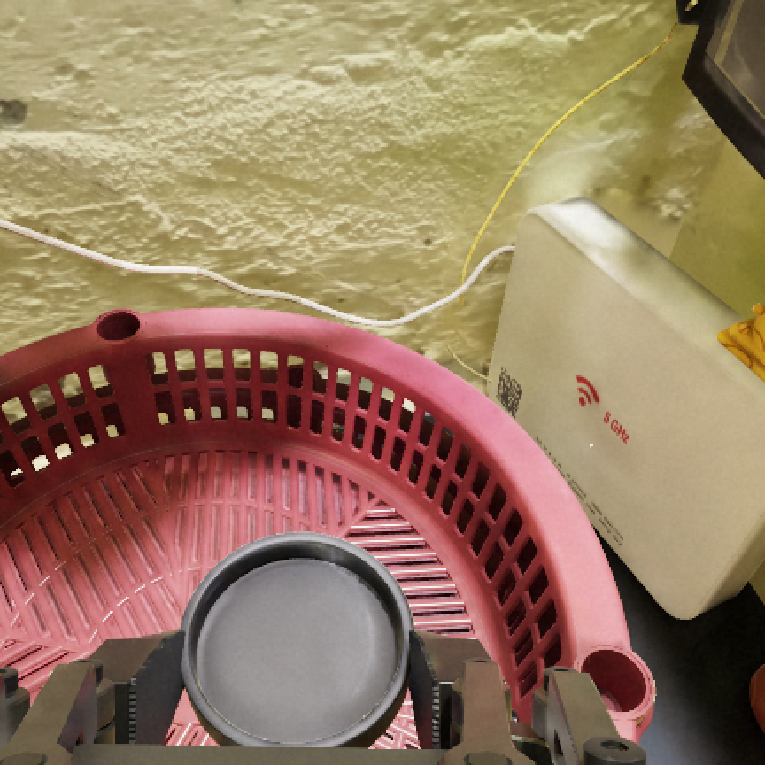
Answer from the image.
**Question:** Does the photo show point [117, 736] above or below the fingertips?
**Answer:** below

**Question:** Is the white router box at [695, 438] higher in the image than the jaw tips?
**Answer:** yes

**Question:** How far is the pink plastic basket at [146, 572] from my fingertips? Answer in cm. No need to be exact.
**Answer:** 16 centimetres

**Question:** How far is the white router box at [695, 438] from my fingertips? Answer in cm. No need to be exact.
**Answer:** 27 centimetres

